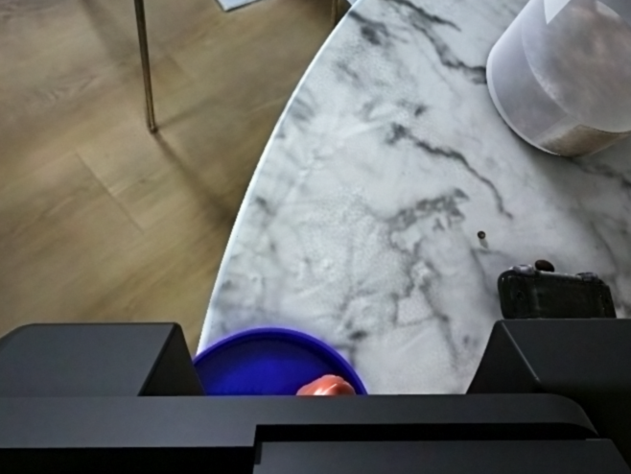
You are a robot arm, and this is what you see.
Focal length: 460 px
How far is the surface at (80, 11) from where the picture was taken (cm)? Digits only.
102.3

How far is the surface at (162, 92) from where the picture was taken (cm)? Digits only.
101.5

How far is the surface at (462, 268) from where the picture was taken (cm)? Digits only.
22.7

